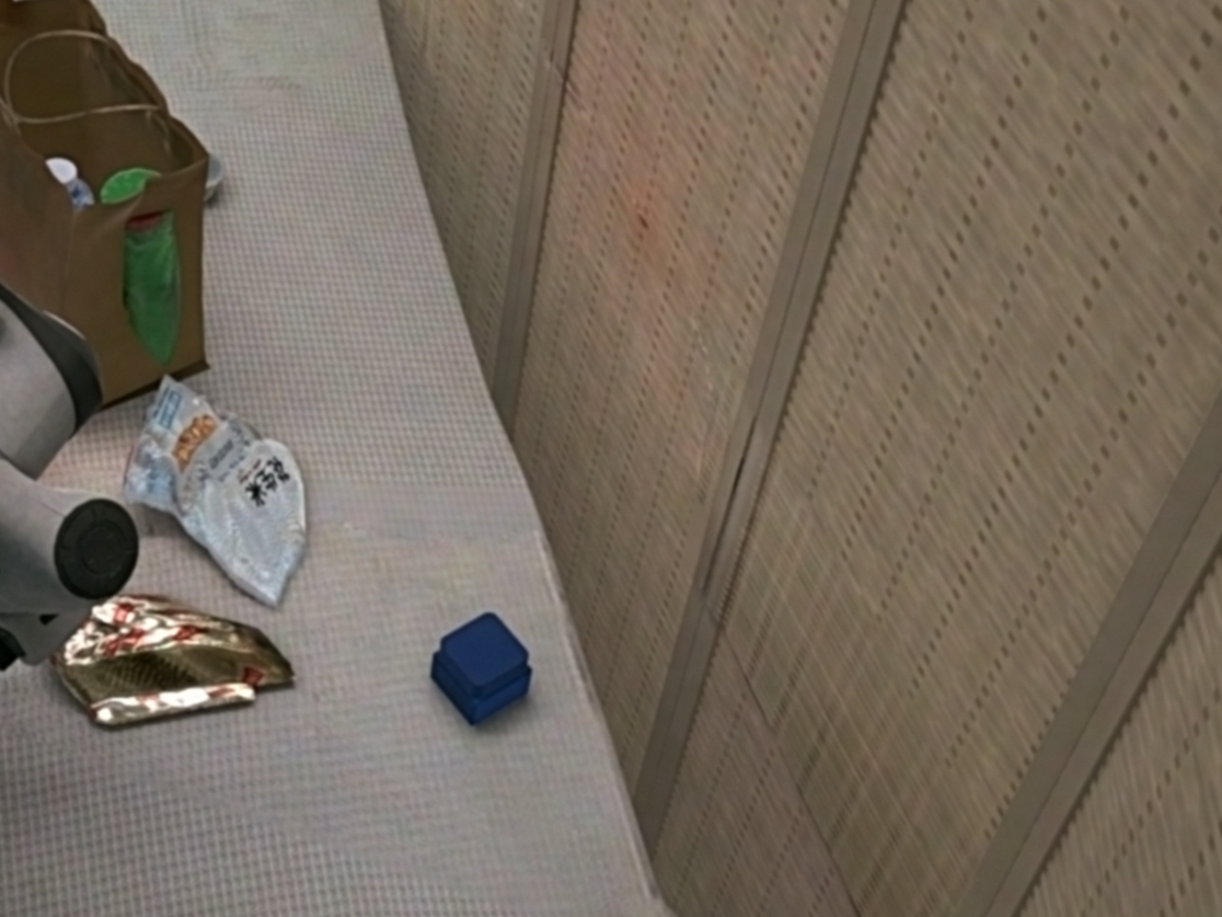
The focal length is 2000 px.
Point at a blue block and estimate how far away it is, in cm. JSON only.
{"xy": [485, 651], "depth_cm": 170.0}
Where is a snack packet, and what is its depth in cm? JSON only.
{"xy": [230, 470], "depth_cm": 181.8}
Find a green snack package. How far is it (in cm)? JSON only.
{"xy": [150, 327], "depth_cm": 185.8}
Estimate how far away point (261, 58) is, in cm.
221.6
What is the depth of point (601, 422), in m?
2.090
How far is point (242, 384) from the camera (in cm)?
192.3
